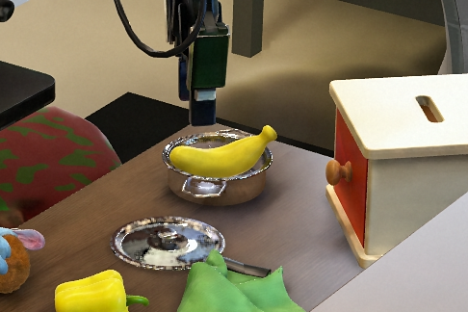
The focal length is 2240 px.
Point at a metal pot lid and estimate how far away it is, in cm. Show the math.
Position in the image: (178, 242)
Endpoints: (110, 243), (225, 243)
Apparent size = 225 − 110 = 115 px
Physical size ≈ 9.9 cm
Distance from the camera = focal length × physical size / apparent size = 2240 × 9.9 / 115 = 192.8 cm
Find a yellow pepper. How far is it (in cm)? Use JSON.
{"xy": [80, 305], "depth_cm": 176.3}
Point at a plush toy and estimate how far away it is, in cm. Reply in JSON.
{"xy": [8, 247], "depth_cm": 182.0}
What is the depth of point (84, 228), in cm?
194.8
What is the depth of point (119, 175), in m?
2.044
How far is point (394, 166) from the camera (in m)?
1.864
